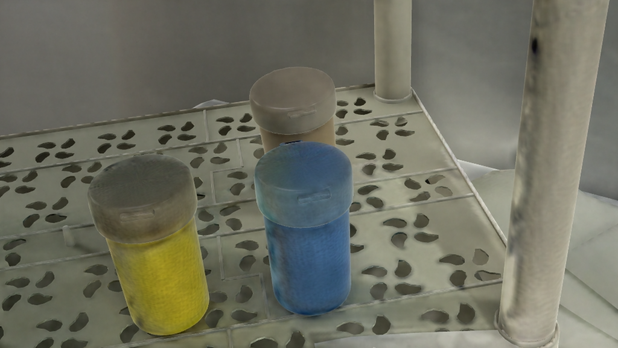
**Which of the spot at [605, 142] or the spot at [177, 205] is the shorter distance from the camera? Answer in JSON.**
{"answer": "spot at [177, 205]"}

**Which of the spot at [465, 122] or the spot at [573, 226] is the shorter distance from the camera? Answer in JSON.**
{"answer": "spot at [573, 226]"}

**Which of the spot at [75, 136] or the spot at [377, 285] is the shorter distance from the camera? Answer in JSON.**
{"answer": "spot at [377, 285]"}

